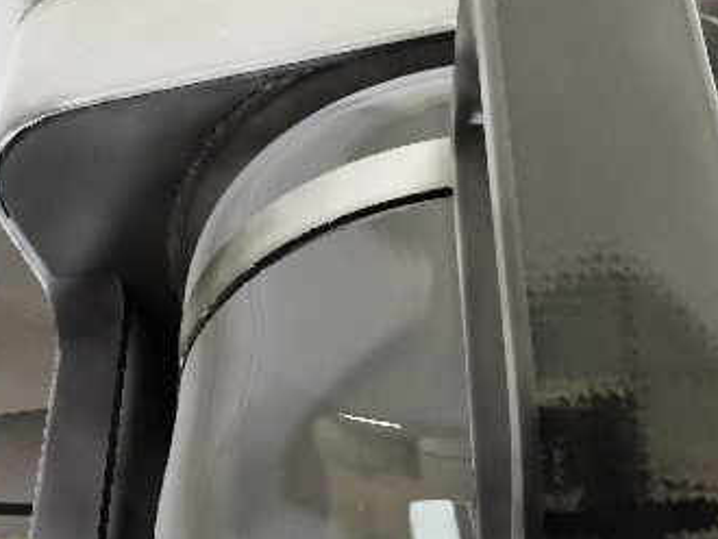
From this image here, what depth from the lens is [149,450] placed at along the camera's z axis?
0.33 meters

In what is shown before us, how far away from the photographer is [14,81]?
29.9 centimetres

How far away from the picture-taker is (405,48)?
0.889ft

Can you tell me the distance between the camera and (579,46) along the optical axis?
185 mm

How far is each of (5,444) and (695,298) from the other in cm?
59.1

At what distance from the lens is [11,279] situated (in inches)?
23.78

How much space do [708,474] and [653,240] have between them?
1.22 inches

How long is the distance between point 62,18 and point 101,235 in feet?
0.16

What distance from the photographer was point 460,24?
0.23m

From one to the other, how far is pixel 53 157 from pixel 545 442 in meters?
0.17

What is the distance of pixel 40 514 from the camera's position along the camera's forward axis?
0.965 ft

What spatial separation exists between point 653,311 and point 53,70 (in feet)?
0.57

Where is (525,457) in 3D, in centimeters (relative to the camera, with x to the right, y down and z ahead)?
(1.8, 2.0, 14.7)

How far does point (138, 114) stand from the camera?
28.4cm

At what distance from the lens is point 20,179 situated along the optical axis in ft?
0.98

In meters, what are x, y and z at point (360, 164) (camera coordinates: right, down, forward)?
(0.000, -0.020, 0.259)

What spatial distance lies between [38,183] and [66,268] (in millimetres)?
28

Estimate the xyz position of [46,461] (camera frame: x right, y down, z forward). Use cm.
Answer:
(-6.9, 4.2, 30.3)
